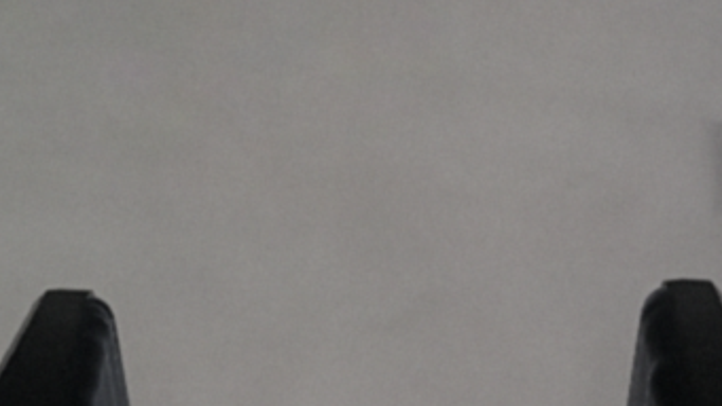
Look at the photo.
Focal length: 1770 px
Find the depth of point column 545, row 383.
The depth is 247 mm.

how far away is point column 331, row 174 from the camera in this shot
234 mm.

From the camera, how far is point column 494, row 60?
230 mm or so.

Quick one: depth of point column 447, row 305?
The camera is 241 mm from point column 447, row 305.

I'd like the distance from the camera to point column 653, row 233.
240 mm or so.

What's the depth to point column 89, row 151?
230 mm.

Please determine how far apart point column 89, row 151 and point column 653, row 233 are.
Close to 76 mm.

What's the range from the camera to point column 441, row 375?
Looks like 245 mm.

